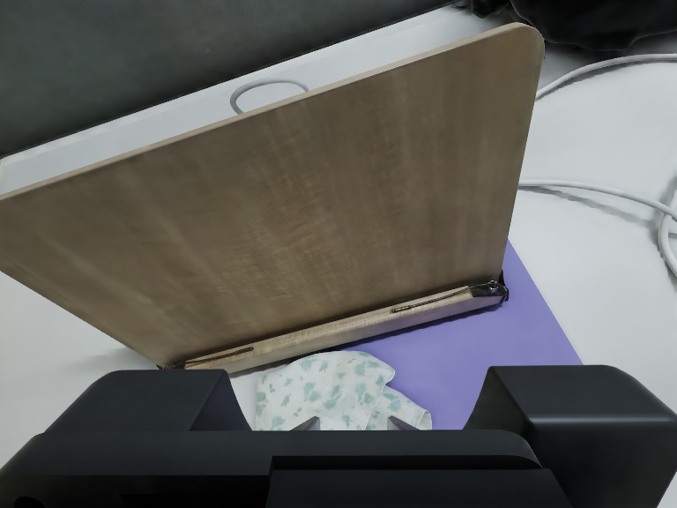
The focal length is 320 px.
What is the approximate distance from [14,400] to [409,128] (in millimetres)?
604

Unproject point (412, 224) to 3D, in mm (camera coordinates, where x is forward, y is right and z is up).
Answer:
(264, 61, 25)

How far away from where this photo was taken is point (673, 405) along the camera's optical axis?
0.305m

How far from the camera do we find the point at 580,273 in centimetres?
35.8

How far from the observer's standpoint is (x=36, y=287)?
25.4 centimetres

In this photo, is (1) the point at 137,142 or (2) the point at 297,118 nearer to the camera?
(2) the point at 297,118

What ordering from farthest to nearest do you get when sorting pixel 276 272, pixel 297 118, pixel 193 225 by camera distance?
pixel 276 272 → pixel 193 225 → pixel 297 118

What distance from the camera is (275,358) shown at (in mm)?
360

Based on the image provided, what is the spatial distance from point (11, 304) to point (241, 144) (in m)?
0.545

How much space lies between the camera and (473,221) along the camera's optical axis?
272 millimetres

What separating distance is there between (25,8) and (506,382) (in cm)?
67.3

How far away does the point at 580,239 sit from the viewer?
370 mm

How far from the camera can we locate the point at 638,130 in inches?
15.79

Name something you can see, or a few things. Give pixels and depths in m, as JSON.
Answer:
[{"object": "white cable", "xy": [661, 209], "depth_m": 0.340}, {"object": "brown wooden board", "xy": [309, 235], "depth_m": 0.257}]

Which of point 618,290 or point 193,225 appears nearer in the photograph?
point 193,225

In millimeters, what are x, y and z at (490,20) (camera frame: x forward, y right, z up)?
(502, 241, 370)

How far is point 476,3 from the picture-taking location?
0.507 m

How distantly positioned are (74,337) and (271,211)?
41.3cm
